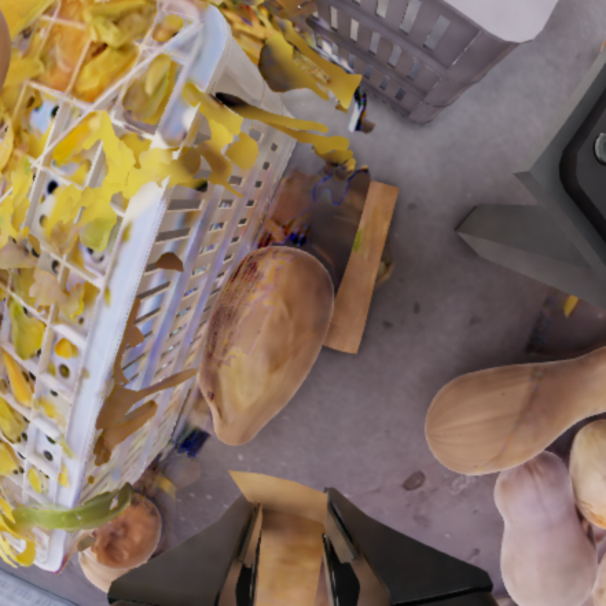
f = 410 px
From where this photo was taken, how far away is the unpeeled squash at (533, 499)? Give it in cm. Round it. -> 41
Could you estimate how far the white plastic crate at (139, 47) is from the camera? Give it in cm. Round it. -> 17
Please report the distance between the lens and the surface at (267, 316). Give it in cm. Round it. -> 37
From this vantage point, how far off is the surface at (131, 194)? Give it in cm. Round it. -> 19
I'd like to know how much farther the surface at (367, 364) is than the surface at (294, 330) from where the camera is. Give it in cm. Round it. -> 12
